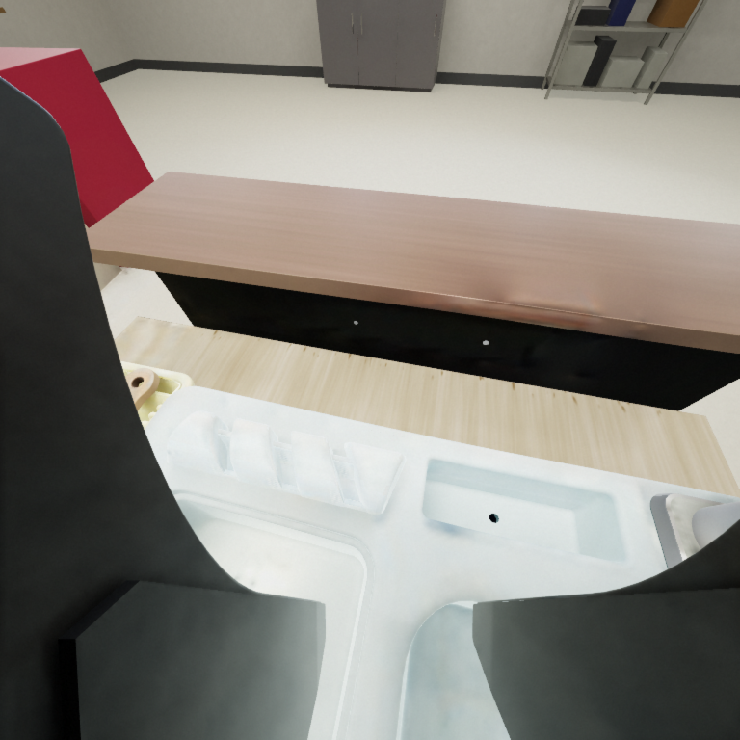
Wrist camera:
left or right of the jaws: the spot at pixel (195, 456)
left

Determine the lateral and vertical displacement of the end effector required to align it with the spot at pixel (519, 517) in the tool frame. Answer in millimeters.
right by 82, down by 19

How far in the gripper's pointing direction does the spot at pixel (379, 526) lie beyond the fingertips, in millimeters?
54

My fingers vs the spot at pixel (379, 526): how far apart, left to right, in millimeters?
left by 4

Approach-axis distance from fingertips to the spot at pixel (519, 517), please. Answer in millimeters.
89

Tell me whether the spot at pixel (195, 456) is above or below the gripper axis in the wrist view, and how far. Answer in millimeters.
up by 28

